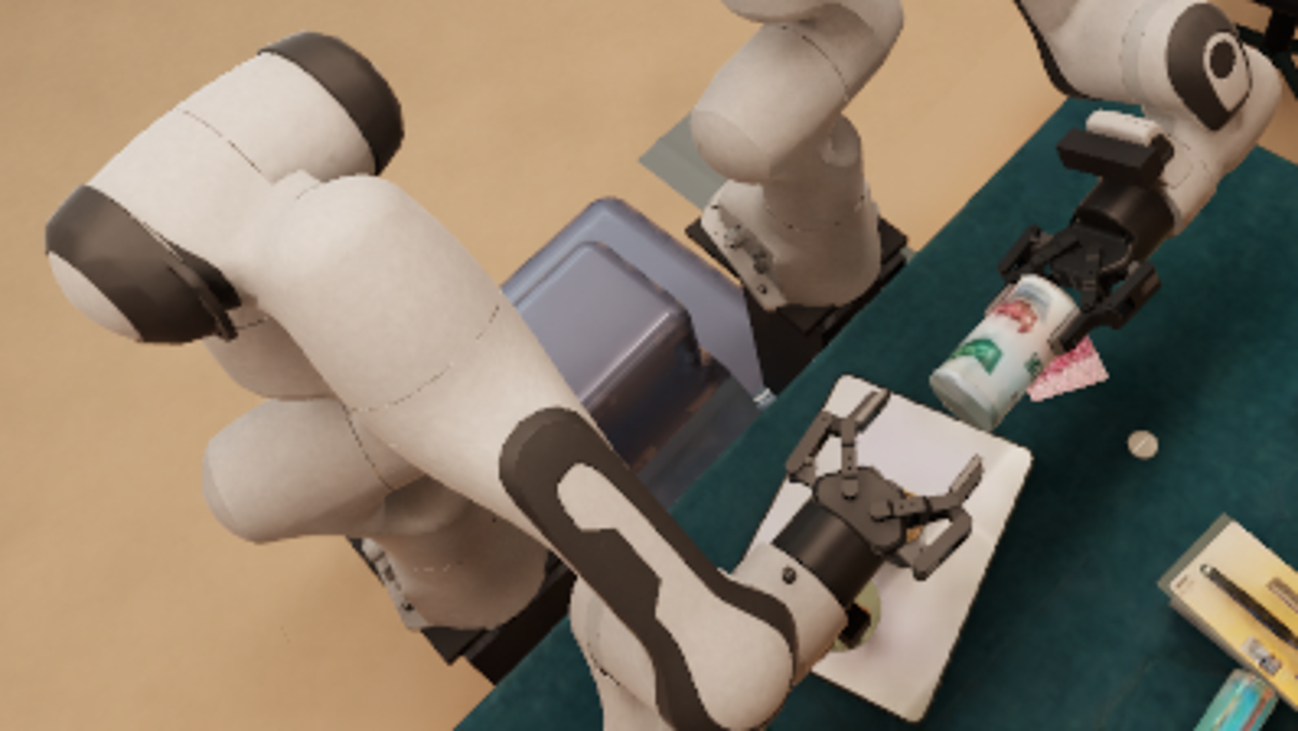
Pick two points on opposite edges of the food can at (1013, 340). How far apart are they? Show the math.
Actual span ≈ 6.2 cm
Opposite edges: (987, 316), (1044, 368)
Apparent span = sqrt((1044 - 987)^2 + (368 - 316)^2) = 77 px
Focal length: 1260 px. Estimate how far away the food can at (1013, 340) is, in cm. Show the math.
Depth = focal length * actual span / apparent span = 1260 * 6.2 / 77 = 101.5 cm
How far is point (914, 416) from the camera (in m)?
1.349
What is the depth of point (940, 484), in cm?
130.4
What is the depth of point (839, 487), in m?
0.974
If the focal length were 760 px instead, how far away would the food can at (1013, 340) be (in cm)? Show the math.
Depth = focal length * actual span / apparent span = 760 * 6.2 / 77 = 61.2 cm
